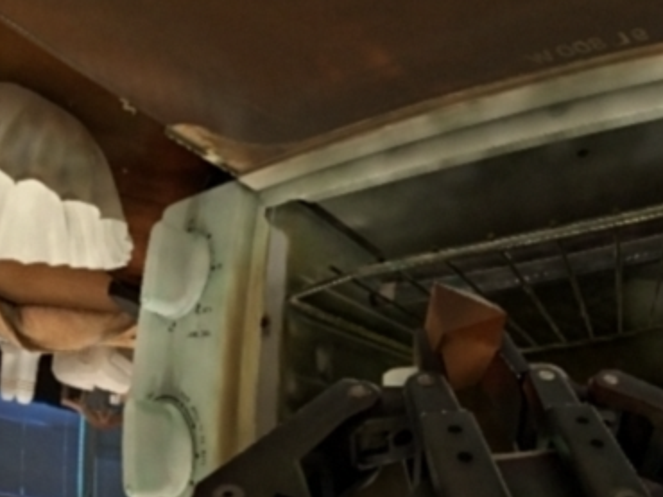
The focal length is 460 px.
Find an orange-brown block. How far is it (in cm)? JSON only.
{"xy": [468, 357], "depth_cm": 14.9}
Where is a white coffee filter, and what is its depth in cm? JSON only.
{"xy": [27, 156], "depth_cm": 13.2}
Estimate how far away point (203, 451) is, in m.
0.15
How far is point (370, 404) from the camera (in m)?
0.11
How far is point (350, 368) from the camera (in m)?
0.22
